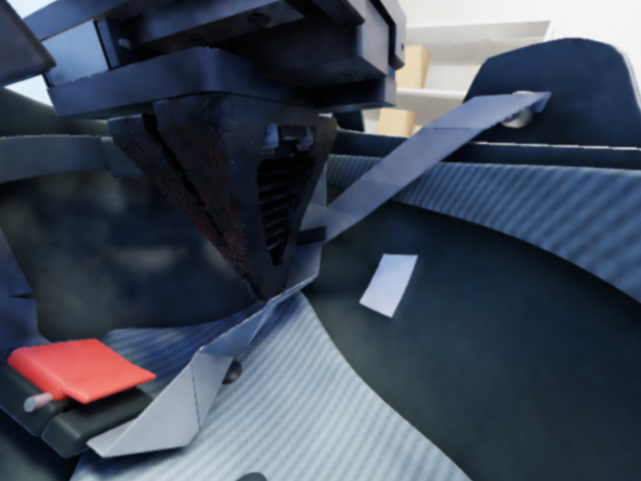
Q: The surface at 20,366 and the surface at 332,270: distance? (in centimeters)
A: 11.1
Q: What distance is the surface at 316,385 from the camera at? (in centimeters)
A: 9.6
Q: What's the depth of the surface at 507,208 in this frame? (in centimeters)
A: 6.5
